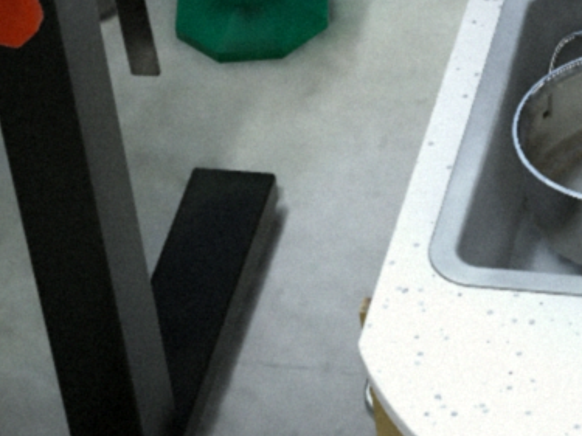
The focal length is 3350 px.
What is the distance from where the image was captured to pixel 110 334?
226.9 centimetres

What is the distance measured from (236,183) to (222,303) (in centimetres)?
13.4

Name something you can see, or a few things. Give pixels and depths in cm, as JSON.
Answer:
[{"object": "green stand", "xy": [219, 14], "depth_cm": 277.3}]

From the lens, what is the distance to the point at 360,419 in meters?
2.441

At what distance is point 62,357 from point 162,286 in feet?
0.769

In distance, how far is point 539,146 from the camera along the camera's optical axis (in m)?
1.843

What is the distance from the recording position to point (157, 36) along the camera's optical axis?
2.799 meters

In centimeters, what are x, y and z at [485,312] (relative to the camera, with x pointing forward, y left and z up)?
(169.2, -9.8, -4.8)

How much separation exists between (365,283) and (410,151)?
0.503 feet

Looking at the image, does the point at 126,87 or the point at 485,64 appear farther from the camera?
the point at 126,87

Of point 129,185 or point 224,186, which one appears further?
point 224,186

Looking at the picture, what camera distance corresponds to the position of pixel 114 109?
221.5 centimetres

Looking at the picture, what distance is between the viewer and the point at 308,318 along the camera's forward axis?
2526 mm

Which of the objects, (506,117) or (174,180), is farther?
(174,180)

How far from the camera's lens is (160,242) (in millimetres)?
2608

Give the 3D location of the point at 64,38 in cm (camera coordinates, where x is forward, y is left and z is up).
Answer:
(210.2, 14.2, 11.3)

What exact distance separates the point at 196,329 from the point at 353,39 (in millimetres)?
389

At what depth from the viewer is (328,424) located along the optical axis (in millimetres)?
2441
